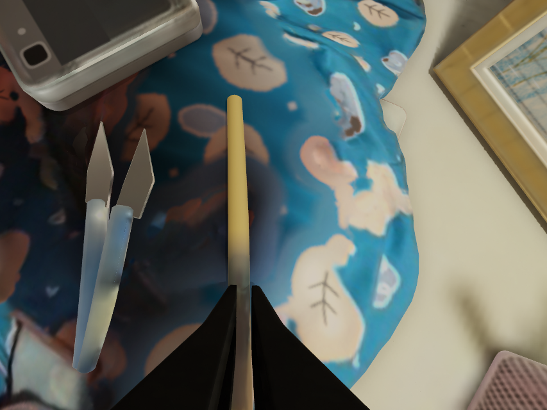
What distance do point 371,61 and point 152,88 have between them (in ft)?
0.398

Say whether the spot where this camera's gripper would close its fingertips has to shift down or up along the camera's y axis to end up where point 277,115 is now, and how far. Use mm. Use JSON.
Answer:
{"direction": "up", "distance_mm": 82}

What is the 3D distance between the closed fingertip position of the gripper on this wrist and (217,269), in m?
0.017

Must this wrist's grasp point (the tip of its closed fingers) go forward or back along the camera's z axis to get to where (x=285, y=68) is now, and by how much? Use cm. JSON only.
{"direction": "forward", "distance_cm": 2.5}

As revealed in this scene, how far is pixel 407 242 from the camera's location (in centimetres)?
14.2

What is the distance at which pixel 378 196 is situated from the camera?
135mm

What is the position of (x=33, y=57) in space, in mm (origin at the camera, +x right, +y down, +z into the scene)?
(-104, -64, 109)

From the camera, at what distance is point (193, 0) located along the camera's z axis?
0.122 m

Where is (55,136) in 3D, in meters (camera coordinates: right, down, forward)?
(-0.110, -0.035, 0.127)

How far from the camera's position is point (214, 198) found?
121 millimetres

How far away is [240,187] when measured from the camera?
11.6 centimetres

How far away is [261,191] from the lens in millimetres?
125

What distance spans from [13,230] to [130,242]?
0.174 feet

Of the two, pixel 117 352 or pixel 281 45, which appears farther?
pixel 281 45

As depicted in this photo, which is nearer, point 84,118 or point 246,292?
point 246,292

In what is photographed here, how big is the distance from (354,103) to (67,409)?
0.605ft

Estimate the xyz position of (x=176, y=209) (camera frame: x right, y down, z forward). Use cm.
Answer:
(-4.4, 0.2, 11.9)

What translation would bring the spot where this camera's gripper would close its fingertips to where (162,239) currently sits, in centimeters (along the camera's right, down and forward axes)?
(-3.7, -2.3, 0.3)

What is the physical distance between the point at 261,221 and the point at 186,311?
0.050 meters

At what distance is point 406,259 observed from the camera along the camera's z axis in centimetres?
13.9

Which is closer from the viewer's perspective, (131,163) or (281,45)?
(131,163)

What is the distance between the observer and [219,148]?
0.413 ft

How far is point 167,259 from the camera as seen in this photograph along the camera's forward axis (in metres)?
0.115

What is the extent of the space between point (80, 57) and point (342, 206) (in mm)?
133
